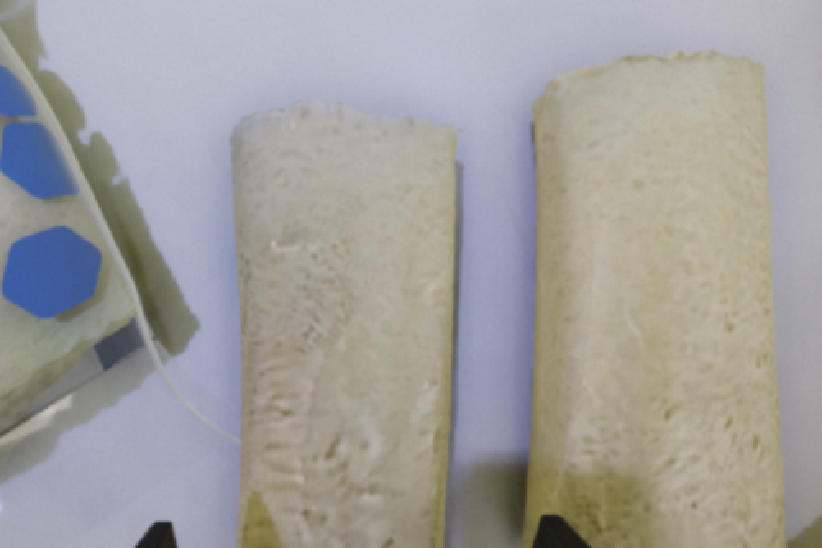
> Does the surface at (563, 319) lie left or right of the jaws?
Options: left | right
right
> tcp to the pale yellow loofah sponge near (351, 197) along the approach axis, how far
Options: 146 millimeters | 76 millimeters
76 millimeters
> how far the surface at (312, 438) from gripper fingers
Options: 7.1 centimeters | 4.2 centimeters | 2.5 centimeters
4.2 centimeters
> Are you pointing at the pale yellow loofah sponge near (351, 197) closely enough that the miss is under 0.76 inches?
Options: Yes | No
No
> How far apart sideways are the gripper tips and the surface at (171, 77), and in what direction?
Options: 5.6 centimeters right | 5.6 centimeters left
5.6 centimeters left
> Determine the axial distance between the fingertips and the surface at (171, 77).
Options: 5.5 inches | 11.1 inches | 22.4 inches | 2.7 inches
5.5 inches
